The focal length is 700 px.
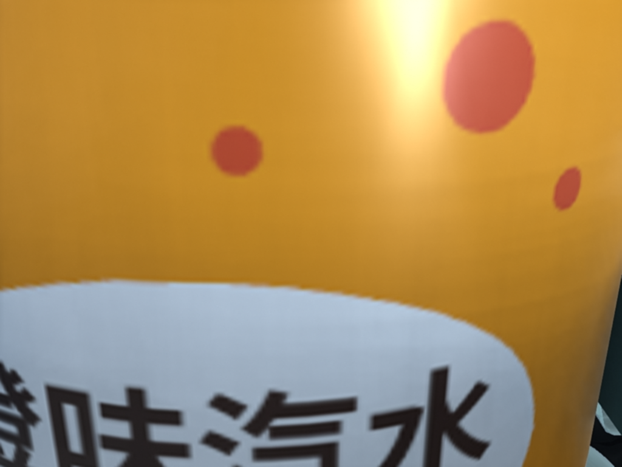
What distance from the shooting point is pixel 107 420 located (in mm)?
40

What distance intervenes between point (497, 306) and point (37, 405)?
28mm

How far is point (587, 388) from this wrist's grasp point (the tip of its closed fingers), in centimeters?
4.2

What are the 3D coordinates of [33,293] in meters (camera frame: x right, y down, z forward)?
(-0.015, 0.003, 0.038)

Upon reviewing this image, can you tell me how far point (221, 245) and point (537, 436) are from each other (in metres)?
0.03

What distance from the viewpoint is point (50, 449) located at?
43 mm

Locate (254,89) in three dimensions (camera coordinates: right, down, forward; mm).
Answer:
(-3, -7, 33)

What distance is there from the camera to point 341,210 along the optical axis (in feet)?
0.12

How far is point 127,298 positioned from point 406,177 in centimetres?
1.6

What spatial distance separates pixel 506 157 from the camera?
1.47 inches

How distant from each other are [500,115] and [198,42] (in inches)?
0.62

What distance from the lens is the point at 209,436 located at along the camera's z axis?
4.0cm

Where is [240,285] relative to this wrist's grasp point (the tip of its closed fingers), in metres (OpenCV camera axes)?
(0.002, 0.004, -0.047)

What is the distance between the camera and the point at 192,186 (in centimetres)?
3.4

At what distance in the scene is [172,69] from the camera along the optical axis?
3.2cm

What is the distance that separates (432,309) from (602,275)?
0.02m

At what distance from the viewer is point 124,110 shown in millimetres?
33

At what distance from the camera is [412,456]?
0.04 m

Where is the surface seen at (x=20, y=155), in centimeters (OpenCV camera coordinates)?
(-1.5, -0.4, 3.5)
